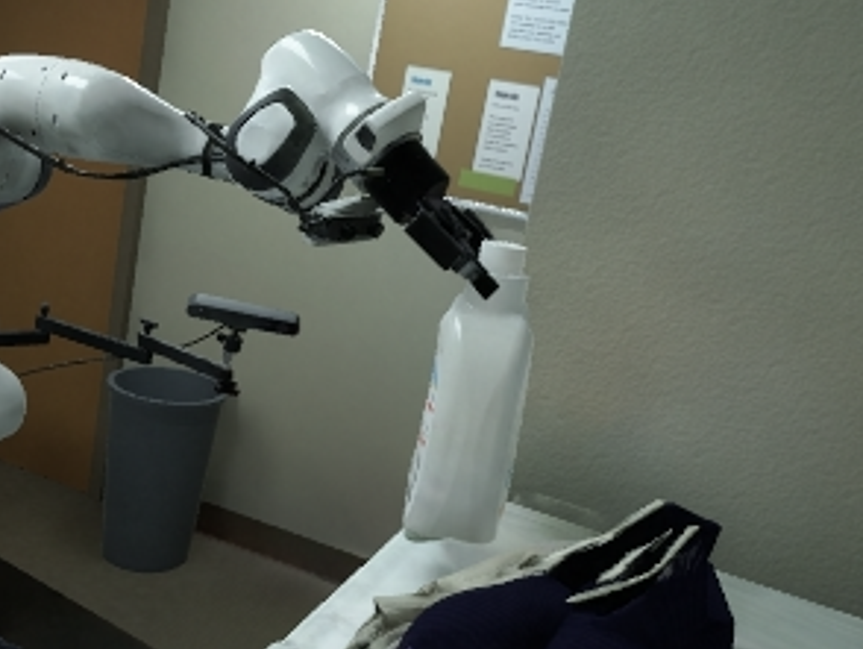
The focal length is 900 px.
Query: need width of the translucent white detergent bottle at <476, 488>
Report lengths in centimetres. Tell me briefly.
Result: Just about 9.6 cm.
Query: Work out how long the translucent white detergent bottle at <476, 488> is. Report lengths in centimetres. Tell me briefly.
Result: Somewhere around 26.5 cm.
